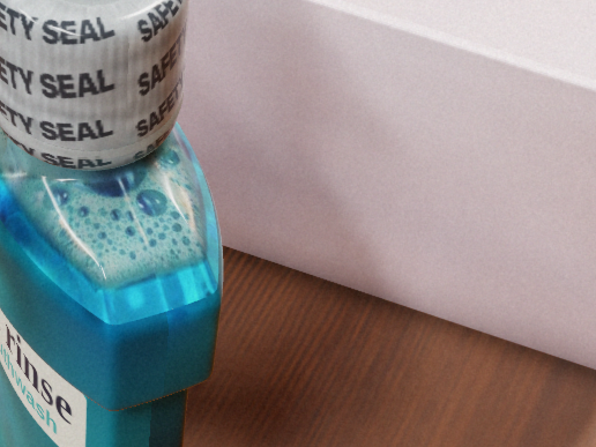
In camera coordinates, the surface at [196, 332] has a depth of 32.0 cm.
Between the surface at [516, 334] and the surface at [163, 202], the one that lies farther from the camera is the surface at [516, 334].
The depth of the surface at [565, 277] is 44.9 cm.
Taking depth into account, the surface at [228, 285] and the surface at [426, 81] are 8.8 cm apart.
